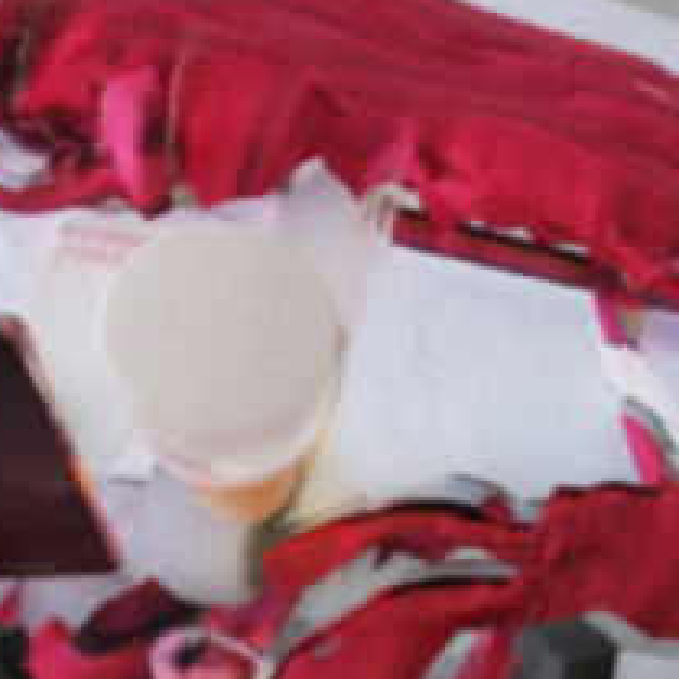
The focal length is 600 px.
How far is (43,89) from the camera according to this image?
388 mm

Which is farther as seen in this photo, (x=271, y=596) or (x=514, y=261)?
(x=514, y=261)

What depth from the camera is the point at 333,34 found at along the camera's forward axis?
1.621 ft

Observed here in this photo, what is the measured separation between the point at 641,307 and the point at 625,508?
18.8 cm

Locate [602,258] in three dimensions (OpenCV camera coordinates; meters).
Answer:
(0.184, -0.052, 0.386)

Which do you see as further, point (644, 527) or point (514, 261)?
point (514, 261)

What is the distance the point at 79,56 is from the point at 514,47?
39.1cm

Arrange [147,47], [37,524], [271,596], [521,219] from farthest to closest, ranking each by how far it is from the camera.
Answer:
1. [147,47]
2. [521,219]
3. [271,596]
4. [37,524]

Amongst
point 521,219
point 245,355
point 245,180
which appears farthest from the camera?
point 521,219

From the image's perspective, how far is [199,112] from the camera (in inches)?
15.28

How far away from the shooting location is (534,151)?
17.45 inches

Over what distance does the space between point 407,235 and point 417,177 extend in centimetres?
4.3

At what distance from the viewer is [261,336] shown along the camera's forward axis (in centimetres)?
15.7

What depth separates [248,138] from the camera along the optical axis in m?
0.387

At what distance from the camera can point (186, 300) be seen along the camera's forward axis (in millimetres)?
159

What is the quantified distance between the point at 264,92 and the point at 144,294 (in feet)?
1.065

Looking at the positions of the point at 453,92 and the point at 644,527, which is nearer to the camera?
the point at 644,527

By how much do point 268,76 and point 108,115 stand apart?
0.468ft

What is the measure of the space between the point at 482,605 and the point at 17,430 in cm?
25.8

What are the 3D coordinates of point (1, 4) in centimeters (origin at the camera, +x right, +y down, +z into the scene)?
(-30.5, -30.4, 42.2)

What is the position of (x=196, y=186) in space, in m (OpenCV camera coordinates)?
(-0.090, -0.096, 0.361)

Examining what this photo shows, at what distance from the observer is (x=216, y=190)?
36.1cm

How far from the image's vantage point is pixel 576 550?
295 millimetres
